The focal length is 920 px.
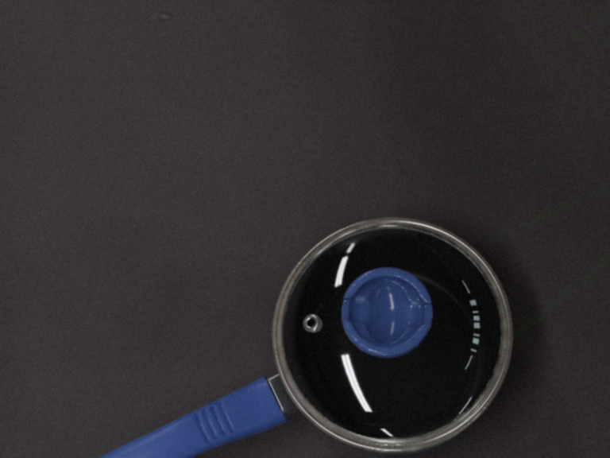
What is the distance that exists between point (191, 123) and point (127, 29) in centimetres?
12.6

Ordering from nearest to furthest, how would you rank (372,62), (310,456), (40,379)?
(310,456), (40,379), (372,62)

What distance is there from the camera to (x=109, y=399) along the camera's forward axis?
760mm

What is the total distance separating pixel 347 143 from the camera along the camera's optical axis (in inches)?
31.89

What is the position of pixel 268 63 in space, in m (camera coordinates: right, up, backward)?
(-0.034, 0.154, -0.849)

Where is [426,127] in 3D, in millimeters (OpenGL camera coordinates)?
(107, 89, -805)

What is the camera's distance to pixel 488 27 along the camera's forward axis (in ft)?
2.723

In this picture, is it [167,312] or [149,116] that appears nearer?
[167,312]

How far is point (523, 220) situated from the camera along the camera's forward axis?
763 millimetres

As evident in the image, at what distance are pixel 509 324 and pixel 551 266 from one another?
0.124 m

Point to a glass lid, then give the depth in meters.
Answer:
[350,320], 0.613 meters

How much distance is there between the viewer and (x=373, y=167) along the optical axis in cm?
79.9

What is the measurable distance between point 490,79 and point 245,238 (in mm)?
259

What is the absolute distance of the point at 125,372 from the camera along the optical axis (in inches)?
30.17

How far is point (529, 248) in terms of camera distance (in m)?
0.755

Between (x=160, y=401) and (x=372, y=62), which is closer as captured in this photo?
(x=160, y=401)

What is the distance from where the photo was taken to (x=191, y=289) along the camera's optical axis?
78.3cm

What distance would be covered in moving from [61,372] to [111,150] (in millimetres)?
206
